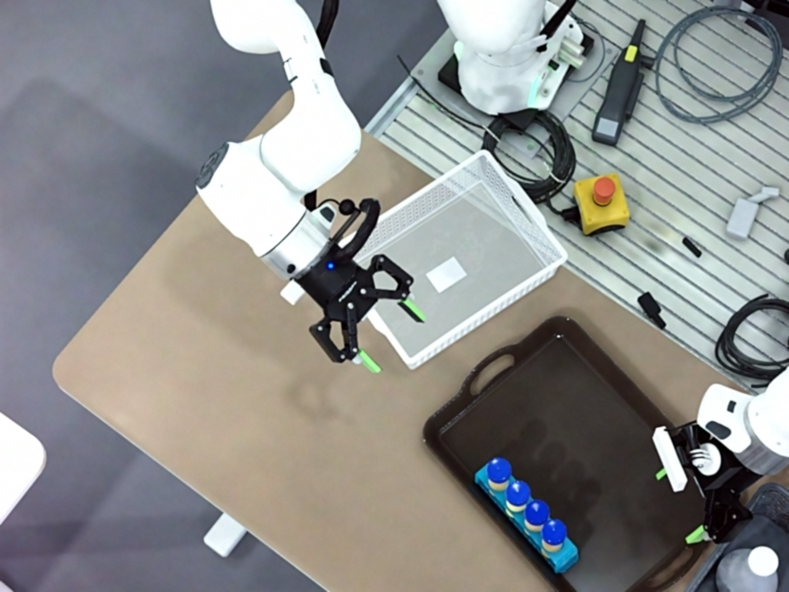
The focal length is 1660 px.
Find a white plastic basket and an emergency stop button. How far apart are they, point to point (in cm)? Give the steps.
White plastic basket: at (474, 242), depth: about 251.6 cm
Emergency stop button: at (605, 204), depth: about 261.2 cm
Difference across the image: about 21.9 cm
Depth difference = 261.2 - 251.6 = 9.6 cm
Total distance = sqrt(difference across the image^2 + depth difference^2) = sqrt(21.9^2 + 9.6^2) = 23.9 cm
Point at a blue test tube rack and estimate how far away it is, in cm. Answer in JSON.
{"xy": [566, 555], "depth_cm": 228.9}
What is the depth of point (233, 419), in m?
2.432
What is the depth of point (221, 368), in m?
2.460
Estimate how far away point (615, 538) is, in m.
2.352
